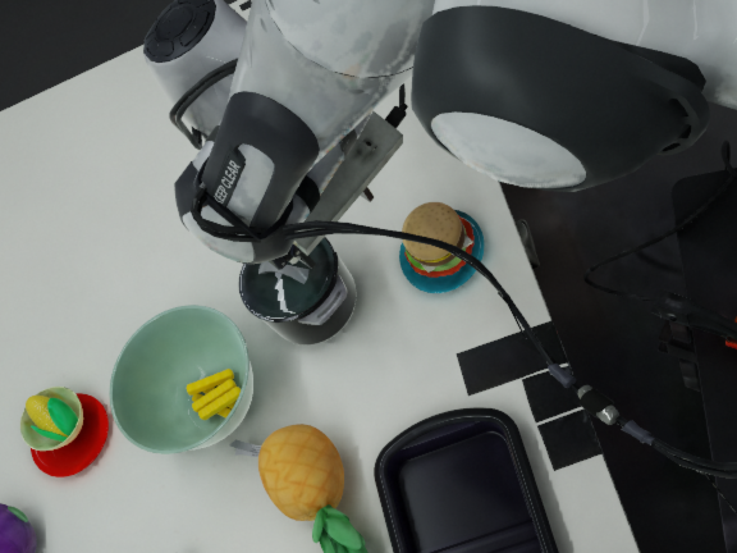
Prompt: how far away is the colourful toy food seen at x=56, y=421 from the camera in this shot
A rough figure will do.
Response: about 1.21 m

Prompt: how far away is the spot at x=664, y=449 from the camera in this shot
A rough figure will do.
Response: about 0.75 m

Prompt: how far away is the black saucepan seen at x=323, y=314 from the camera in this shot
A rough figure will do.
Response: about 1.11 m

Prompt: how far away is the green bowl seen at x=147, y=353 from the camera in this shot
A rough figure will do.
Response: about 1.18 m

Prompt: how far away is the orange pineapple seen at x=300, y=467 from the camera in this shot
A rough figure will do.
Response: about 1.05 m

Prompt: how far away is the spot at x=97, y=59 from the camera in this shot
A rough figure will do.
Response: about 2.63 m

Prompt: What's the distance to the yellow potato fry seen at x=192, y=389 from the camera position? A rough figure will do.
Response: about 1.18 m

